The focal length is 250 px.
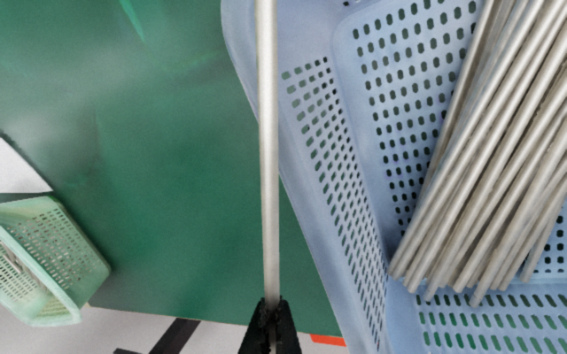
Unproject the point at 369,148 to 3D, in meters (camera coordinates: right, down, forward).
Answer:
(0.071, -0.024, 0.204)

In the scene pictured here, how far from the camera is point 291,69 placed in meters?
0.132

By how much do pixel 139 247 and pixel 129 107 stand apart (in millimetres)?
218

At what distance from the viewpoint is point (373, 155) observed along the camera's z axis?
0.205 meters

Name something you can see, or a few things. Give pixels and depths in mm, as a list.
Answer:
- silver rod (270, 217): 84 mm
- green plastic basket (40, 304): 498 mm
- blue plastic basket (318, 38): 163 mm

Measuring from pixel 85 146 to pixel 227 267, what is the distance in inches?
9.71

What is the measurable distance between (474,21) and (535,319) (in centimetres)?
25.6

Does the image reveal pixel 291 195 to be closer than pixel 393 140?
Yes

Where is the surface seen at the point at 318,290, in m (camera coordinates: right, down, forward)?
(0.041, 0.135, 0.292)

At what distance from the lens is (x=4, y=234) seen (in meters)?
0.313

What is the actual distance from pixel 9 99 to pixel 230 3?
1.399 feet

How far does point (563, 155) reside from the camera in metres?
0.140

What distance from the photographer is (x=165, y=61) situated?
0.238m

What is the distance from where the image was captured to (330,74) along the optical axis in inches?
6.95

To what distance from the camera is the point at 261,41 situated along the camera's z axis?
6.5cm

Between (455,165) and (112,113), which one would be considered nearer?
(455,165)

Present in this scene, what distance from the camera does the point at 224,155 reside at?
25.9 centimetres
